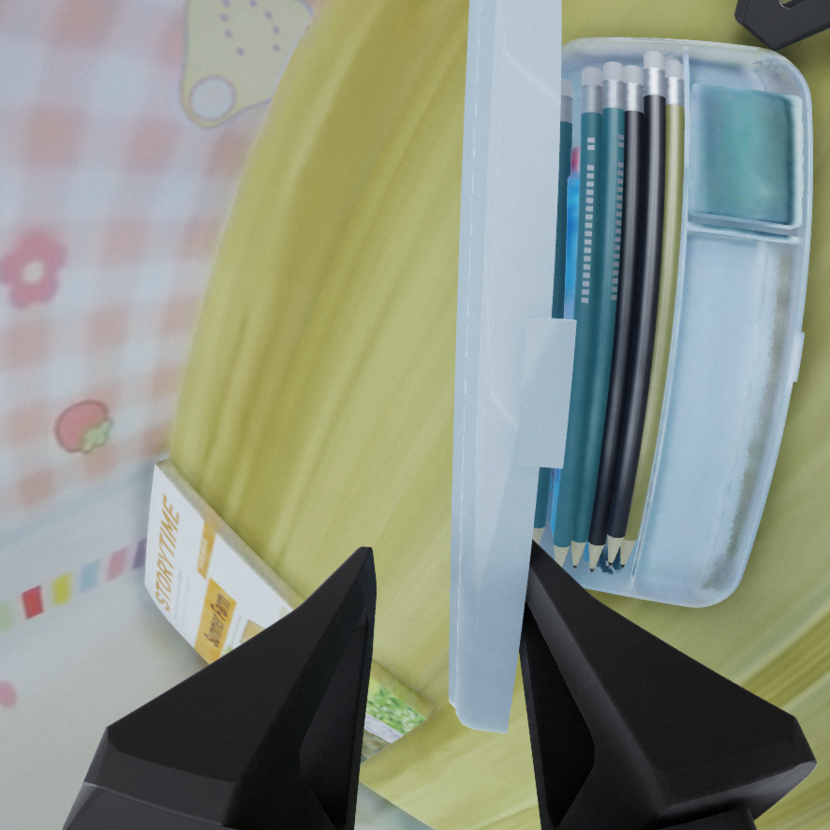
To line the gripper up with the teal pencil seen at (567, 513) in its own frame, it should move 4.3 centimeters to the right and 3.1 centimeters down.
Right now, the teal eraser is 15.2 centimeters from the gripper tips.
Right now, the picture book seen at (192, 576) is 29.7 centimeters from the gripper tips.
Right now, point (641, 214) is 12.0 centimeters from the gripper tips.
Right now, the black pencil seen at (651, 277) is 10.6 centimeters from the gripper tips.
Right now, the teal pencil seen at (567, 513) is 7.8 centimeters from the gripper tips.
